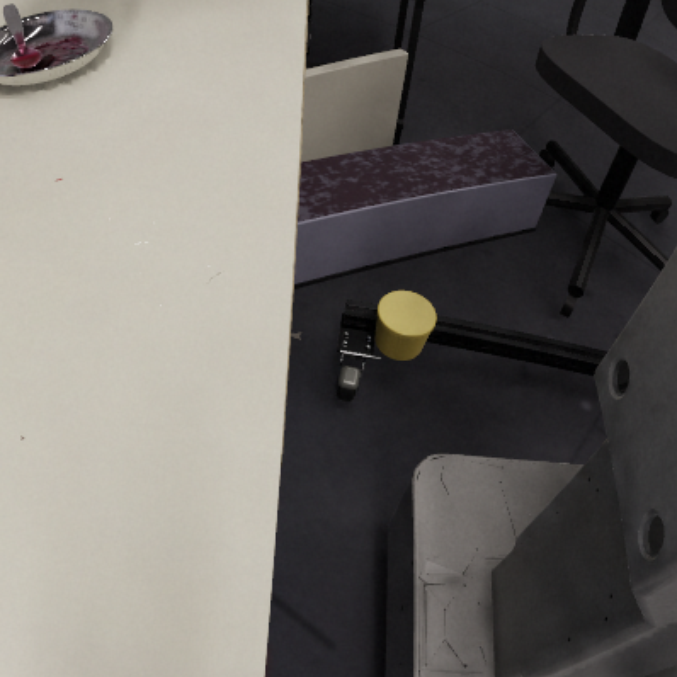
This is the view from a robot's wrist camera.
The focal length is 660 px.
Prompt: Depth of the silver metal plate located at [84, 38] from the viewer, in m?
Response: 0.589

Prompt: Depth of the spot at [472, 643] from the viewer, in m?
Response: 0.759

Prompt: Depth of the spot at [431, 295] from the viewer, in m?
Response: 1.469

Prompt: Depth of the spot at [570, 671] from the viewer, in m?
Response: 0.584

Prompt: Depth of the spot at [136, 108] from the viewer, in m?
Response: 0.509

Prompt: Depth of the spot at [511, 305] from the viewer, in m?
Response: 1.484

